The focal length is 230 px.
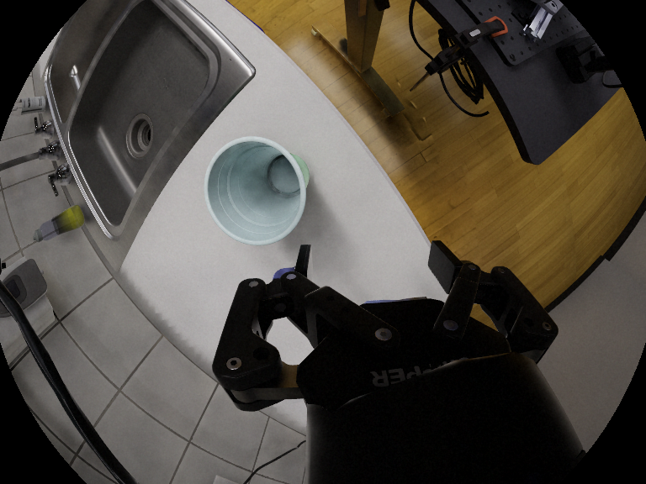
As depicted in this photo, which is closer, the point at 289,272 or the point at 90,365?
the point at 289,272

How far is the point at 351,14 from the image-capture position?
1.325ft

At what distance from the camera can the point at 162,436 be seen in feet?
0.984

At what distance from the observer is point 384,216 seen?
0.294 meters

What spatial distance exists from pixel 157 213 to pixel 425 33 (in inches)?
52.53

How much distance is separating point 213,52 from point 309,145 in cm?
21.0

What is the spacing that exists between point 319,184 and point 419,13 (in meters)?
1.262

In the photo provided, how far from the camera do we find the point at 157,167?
29.7cm

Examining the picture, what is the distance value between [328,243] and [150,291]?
0.420m

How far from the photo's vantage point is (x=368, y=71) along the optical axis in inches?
31.69

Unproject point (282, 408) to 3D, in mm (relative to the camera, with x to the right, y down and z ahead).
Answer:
(-116, 473, 536)

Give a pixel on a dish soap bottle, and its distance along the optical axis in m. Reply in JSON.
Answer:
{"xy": [74, 220], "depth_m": 0.332}

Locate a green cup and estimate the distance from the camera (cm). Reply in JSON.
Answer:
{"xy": [256, 209], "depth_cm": 24.4}

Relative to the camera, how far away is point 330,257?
32.6 centimetres

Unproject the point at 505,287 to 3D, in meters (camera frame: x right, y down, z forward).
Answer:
(0.096, 0.024, 0.095)

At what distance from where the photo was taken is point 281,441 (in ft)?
1.747

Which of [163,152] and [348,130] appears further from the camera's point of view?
[163,152]

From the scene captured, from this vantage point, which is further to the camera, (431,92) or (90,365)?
(431,92)

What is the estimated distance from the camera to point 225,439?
1.367ft
